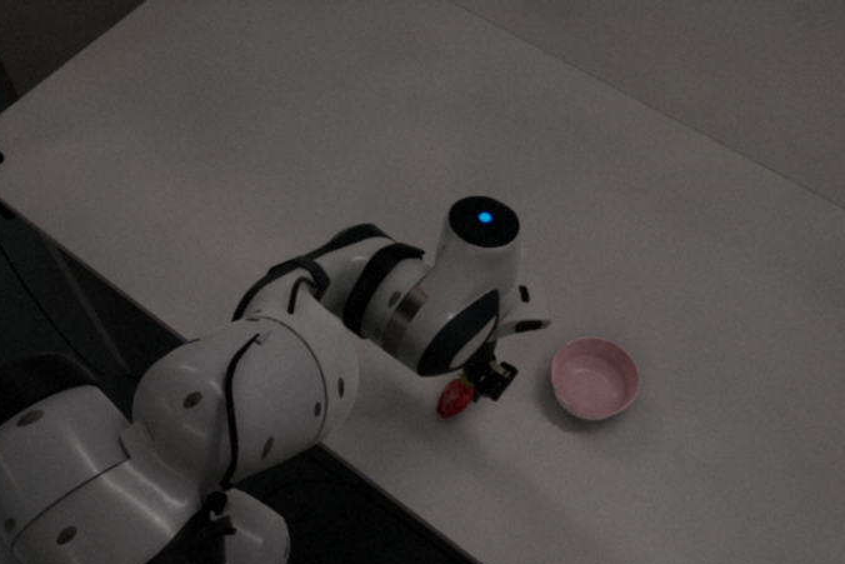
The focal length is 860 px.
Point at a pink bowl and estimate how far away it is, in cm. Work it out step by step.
Pixel: (596, 377)
Endpoints: (575, 338), (613, 415)
Size in pixels = √((613 - 575)² + (415 - 338)²) = 86 px
True size ≈ 12.0 cm
Depth = focal length · true size / size in pixels = 860 · 12.0 / 86 = 120.0 cm
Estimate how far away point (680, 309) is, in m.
1.26
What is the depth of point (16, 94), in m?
2.11
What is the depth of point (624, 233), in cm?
132.3
